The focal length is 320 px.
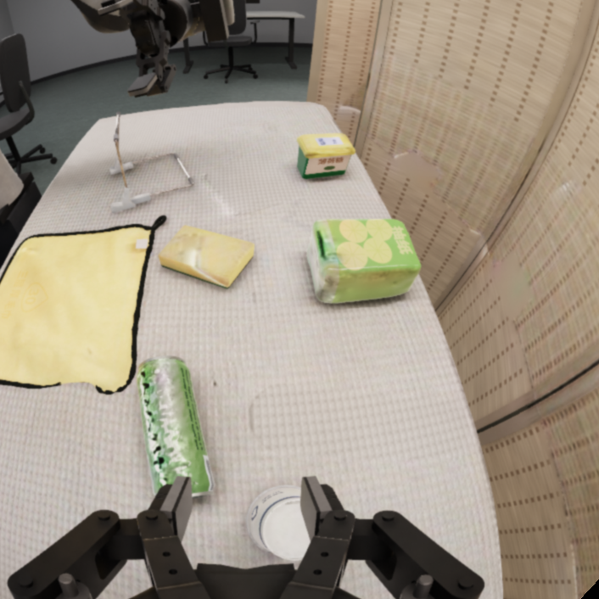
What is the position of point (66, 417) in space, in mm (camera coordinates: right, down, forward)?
(-258, 145, 284)

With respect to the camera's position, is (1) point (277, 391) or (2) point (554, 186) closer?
(1) point (277, 391)

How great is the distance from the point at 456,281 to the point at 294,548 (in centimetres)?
90.2

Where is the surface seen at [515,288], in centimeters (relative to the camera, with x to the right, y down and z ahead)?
(48.8, -1.3, 61.8)

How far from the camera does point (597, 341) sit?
0.349 meters

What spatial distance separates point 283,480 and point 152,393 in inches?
6.10

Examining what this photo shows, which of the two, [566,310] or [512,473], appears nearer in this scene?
[566,310]

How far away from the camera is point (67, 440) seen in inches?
10.61

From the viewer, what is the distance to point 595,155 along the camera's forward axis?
1.209 ft

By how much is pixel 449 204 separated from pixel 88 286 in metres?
0.852

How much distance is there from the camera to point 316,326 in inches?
15.63

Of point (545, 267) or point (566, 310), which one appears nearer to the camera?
point (566, 310)

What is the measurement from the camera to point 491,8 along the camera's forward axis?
396mm

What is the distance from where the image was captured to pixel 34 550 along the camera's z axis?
7.28 inches

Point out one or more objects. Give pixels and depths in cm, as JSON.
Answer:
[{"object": "yellow sponge", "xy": [195, 244], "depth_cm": 41.9}, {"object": "box", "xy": [327, 165], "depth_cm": 55.7}, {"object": "green tissue pack", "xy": [383, 262], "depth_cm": 38.1}, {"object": "yellow towel", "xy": [64, 286], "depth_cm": 38.0}, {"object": "green can", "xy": [183, 433], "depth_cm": 25.5}, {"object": "wire rack", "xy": [138, 198], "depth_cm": 49.2}]

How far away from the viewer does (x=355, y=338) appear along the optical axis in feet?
1.288

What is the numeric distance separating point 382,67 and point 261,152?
1.344ft

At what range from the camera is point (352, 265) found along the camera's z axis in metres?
0.372
